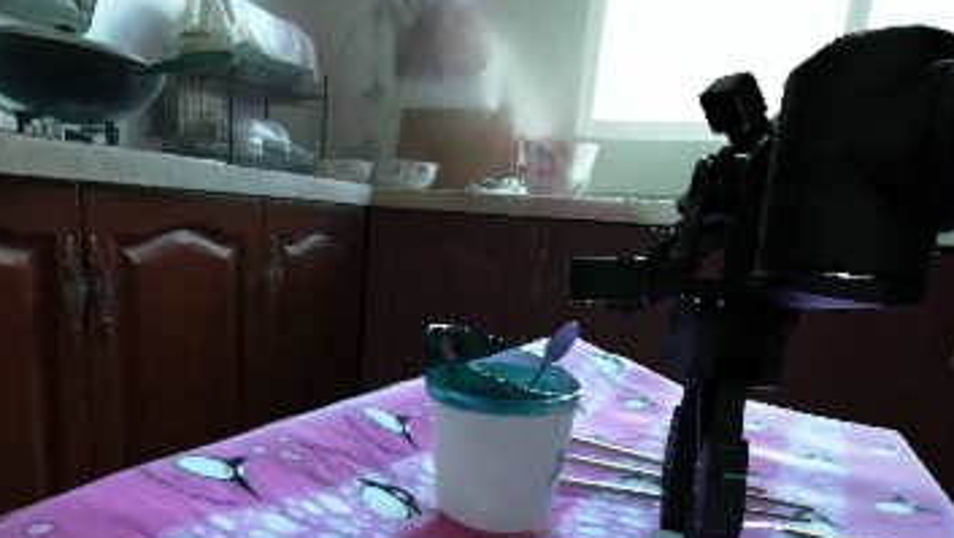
Of the white utensil holder @ [477, 444] and the black wok @ [22, 58], the one with the larger depth is the black wok.
From where the picture was taken, the wire dish rack @ [263, 50] is about 1.797 m away.
The span of the white utensil holder @ [477, 444] from edge to edge is 0.108 m.
